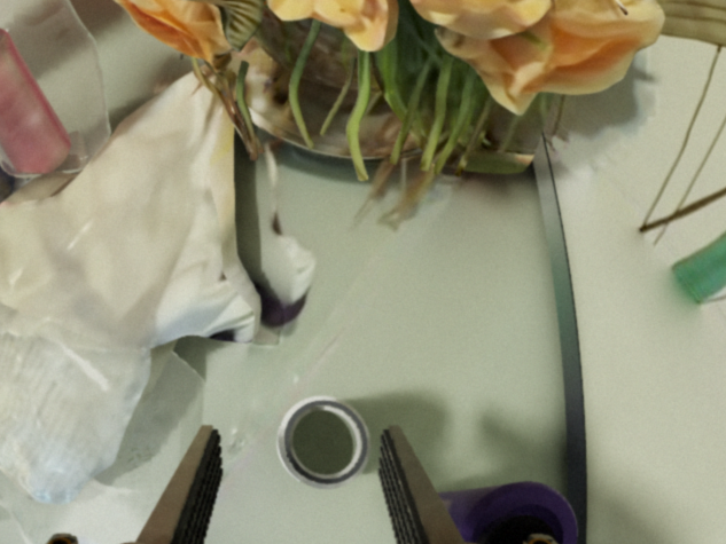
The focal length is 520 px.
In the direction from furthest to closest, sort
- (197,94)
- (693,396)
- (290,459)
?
(197,94) > (693,396) > (290,459)

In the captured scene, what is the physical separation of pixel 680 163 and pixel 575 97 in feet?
0.354

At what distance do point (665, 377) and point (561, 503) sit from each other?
5.32 inches

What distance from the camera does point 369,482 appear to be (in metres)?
0.308

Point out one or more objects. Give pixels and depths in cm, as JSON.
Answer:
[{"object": "white cloth", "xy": [185, 275], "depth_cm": 29.0}]

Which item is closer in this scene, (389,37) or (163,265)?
(389,37)

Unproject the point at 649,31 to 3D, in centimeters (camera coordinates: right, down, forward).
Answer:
(14.5, -11.9, 21.3)

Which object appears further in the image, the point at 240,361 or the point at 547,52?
the point at 240,361

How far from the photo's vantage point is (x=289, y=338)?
0.333 meters

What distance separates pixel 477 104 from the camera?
1.036 ft

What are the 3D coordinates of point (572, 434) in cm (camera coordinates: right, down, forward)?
(14.3, 10.7, 32.0)

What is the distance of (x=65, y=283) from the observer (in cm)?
26.4

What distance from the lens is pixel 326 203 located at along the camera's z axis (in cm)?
36.9

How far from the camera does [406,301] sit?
0.351m

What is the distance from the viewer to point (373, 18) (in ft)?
0.535

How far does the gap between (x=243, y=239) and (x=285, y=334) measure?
74 millimetres

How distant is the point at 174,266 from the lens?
0.288m

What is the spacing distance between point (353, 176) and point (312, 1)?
21.2cm
